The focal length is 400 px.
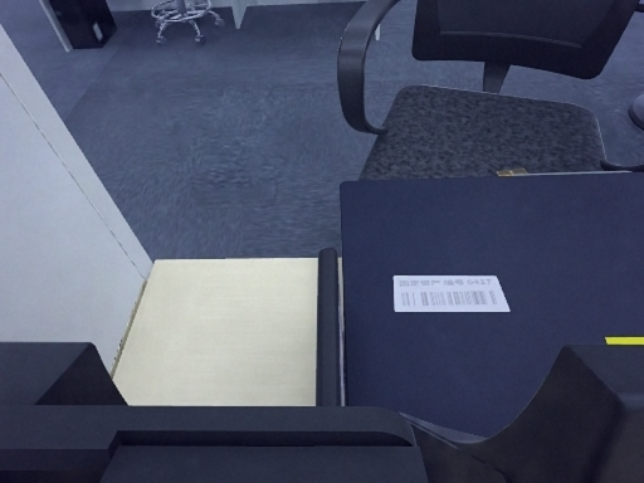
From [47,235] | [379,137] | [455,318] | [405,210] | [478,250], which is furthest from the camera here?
[379,137]

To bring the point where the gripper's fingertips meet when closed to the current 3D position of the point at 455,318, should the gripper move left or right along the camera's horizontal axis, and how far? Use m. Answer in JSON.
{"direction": "right", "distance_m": 0.076}

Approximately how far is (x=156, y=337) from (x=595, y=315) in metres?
0.263

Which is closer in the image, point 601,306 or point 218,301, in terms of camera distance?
point 601,306

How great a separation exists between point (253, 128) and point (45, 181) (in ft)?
5.049

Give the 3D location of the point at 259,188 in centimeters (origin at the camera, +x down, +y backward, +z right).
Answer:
(-19.2, -142.3, -22.4)

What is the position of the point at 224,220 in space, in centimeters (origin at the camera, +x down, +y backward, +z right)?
(-7.0, -132.8, -32.7)

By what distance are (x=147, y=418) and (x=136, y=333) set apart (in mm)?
244

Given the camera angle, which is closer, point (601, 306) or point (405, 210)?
point (601, 306)

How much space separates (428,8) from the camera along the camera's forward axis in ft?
2.866

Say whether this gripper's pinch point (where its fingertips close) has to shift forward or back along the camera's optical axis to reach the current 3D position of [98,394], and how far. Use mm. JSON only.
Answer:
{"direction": "back", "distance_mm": 99}

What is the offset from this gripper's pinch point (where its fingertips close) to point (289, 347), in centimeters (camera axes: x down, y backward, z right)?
(-0.4, -9.2, -2.0)

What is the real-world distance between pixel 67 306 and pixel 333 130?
1516 mm

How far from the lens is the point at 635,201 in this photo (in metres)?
0.276

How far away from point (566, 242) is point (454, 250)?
7.3 cm

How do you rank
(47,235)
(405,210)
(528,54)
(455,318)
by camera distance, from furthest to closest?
(528,54) > (405,210) > (455,318) > (47,235)

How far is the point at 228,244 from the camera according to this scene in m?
1.260

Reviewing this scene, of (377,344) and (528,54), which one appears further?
(528,54)

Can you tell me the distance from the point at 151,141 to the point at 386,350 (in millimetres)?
1664

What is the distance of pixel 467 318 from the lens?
225mm

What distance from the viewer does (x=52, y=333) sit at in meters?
0.193

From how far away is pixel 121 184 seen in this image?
146.9 cm

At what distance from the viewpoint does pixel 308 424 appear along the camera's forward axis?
0.039 meters

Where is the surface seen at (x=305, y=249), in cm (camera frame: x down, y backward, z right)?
(2.5, -123.4, -5.3)

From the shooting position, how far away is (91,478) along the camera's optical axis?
4.1 centimetres

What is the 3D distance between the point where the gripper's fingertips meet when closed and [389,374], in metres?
0.065

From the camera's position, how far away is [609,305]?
227 mm
